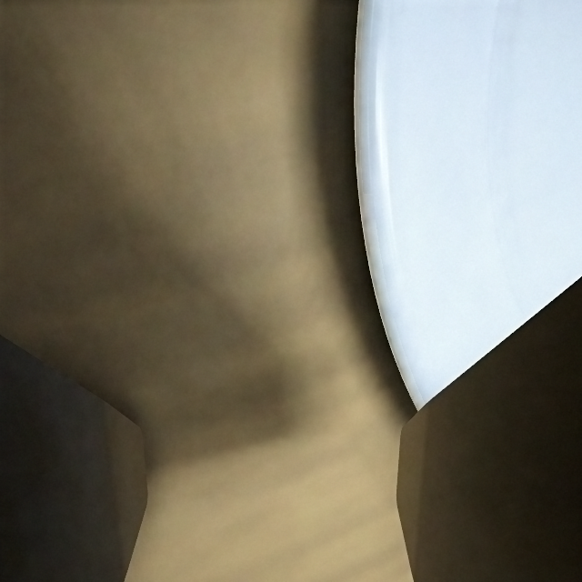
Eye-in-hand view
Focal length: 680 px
how far is pixel [144, 95] from pixel [377, 278] in real life
(in centimeters) A rough figure will do. -> I'd say 4 cm.
Depth of pixel [135, 122] from the viewer, in centimeters? A rough figure will do. -> I'd estimate 8 cm.
Distance between pixel [422, 39] and pixel [534, 206] please
(in centimeters) A rough figure will do. -> Looks like 4 cm.
What depth would a depth sensor at the camera report for pixel [534, 206], in centimeters? A rough figure will do. -> That's 12 cm.
